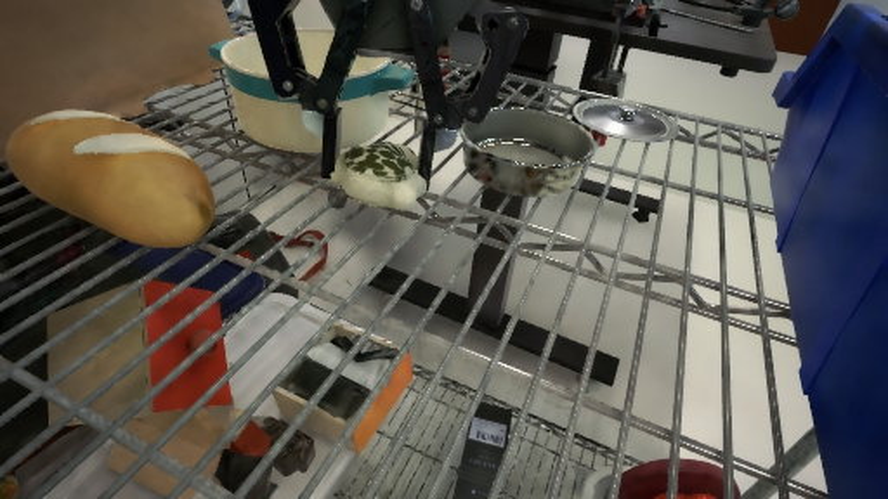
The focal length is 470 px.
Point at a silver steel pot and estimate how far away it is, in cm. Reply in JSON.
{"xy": [528, 144], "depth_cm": 39.4}
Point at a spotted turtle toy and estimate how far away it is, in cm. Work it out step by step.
Pixel: (368, 168)
Edge pixels: (334, 165), (426, 181)
Size in pixels = sqrt((426 - 334)**2 + (181 - 165)**2) = 93 px
Physical size ~ 5.4 cm
Depth = focal length * physical size / size in pixels = 470 * 5.4 / 93 = 27.3 cm
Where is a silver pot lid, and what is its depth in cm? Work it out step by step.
Pixel: (626, 113)
Edge pixels: (572, 109), (679, 131)
Size in pixels = sqrt((679 - 572)**2 + (131 - 109)**2) = 109 px
Physical size ~ 9.8 cm
Depth = focal length * physical size / size in pixels = 470 * 9.8 / 109 = 42.3 cm
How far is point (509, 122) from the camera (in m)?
0.387
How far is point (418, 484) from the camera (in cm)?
87.6
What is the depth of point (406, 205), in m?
0.260
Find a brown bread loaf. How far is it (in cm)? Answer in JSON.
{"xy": [155, 175], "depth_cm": 23.7}
